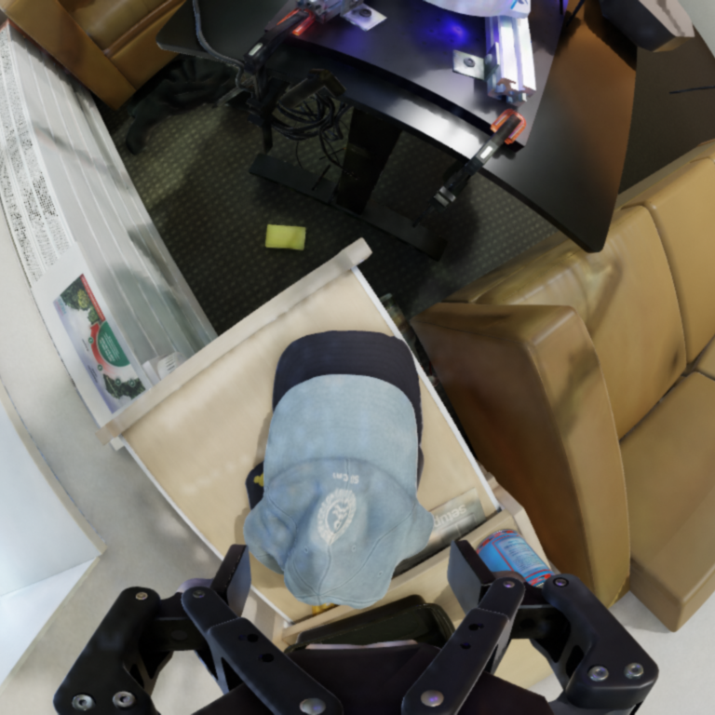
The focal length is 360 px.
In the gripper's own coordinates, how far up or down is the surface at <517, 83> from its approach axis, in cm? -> Up by 37.0 cm
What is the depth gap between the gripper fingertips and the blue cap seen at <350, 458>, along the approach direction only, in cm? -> 18.2 cm
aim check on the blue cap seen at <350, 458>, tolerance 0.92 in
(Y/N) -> Y
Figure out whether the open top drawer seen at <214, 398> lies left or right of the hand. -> Left
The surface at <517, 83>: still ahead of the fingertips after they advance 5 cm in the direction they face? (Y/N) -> Y
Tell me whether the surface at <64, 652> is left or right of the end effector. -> Left
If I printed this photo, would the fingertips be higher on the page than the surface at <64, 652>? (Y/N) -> Y
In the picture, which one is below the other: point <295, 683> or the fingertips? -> Point <295, 683>
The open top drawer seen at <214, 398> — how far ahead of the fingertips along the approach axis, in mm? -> 240 mm
